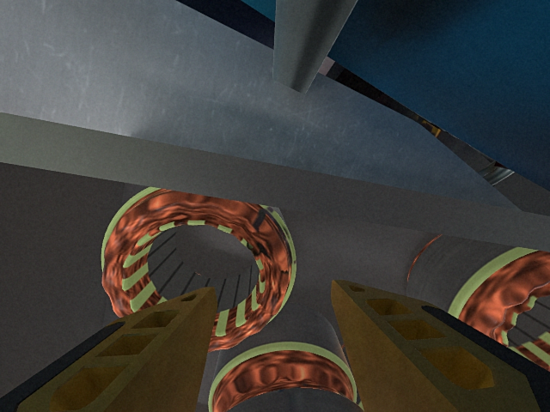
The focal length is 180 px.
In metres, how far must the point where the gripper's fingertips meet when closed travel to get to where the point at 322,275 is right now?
0.090

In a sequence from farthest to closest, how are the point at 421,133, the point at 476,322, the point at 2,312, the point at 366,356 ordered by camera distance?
the point at 421,133 → the point at 476,322 → the point at 2,312 → the point at 366,356

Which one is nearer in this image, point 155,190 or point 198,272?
point 155,190

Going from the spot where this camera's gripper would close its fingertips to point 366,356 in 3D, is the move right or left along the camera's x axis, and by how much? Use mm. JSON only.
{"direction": "right", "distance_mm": 32}

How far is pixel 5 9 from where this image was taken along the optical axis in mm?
120

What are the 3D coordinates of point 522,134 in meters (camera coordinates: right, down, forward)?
(0.153, -0.044, 0.110)

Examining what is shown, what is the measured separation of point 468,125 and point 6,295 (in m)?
0.289

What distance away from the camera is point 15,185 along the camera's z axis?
76mm

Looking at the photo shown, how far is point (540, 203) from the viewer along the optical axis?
94.7 centimetres

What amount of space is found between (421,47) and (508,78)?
4.1 cm

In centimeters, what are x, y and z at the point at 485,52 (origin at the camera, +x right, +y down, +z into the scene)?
(9.2, -6.7, 7.8)

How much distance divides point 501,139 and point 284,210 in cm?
16.0

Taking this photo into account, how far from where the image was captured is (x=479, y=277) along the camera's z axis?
115mm

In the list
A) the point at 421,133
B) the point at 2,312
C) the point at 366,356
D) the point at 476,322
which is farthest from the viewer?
the point at 421,133

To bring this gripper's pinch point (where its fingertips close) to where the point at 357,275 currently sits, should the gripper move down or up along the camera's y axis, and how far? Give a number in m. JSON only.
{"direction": "down", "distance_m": 0.022}

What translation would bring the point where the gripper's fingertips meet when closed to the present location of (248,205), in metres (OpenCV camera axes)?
(-0.013, -0.044, 0.004)

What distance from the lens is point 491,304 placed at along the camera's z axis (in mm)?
109

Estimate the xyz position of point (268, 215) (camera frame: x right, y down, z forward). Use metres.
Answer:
(-0.004, 0.005, 0.102)

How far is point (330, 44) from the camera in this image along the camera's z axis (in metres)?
0.079

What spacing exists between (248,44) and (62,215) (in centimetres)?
16.2

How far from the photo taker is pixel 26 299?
0.312 ft

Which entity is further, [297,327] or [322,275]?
[322,275]

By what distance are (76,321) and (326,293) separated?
20.2cm

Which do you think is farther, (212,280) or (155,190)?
(212,280)

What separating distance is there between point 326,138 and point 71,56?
0.647 feet

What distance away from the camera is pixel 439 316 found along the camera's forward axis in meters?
0.055

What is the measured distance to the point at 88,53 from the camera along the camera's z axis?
5.04 inches
